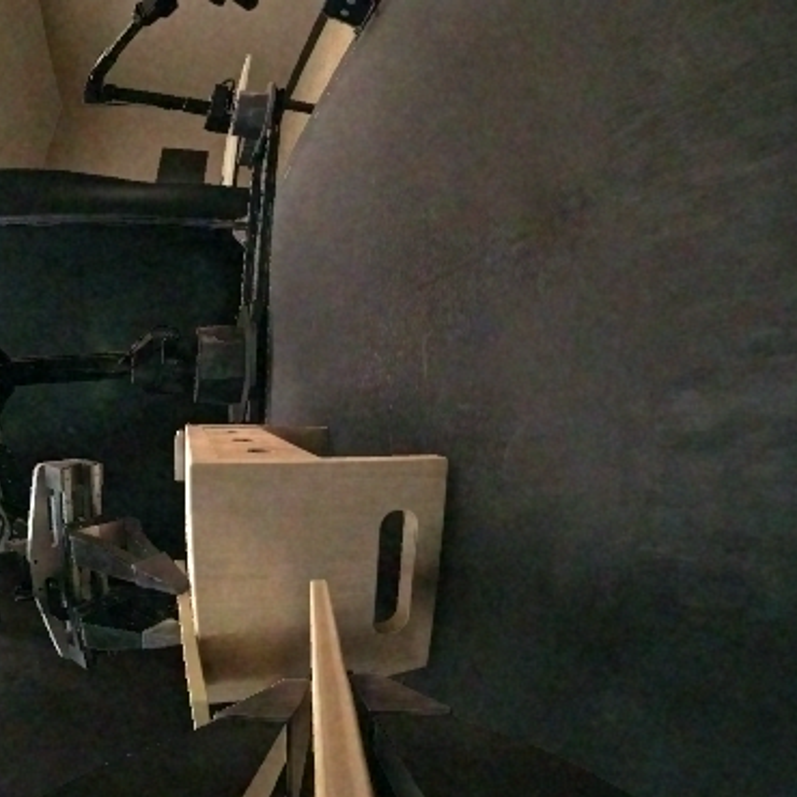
Input: Is the pale yellow strip at column 190, row 638 less than 2 inches from the gripper's fingertips? Answer yes or no.
Output: no
